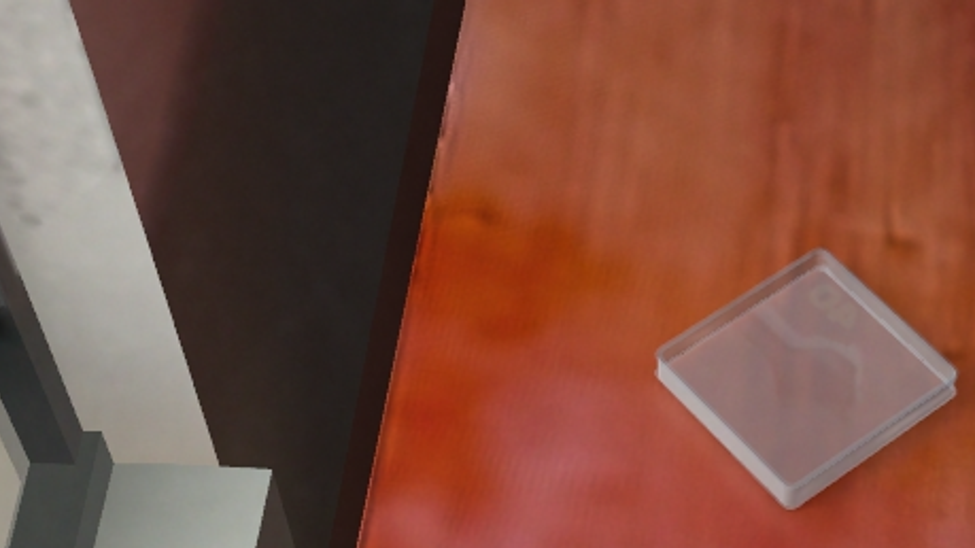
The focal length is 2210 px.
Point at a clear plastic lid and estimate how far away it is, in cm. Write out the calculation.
Position in the image: (767, 368)
Edges: (714, 437), (894, 310)
Apparent span = sqrt((894 - 714)^2 + (437 - 310)^2) = 220 px
True span ≈ 7.1 cm
Depth = focal length * true span / apparent span = 2210 * 7.1 / 220 = 71.3 cm
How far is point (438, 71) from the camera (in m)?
1.733
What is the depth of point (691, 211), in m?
0.720
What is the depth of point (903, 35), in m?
0.767
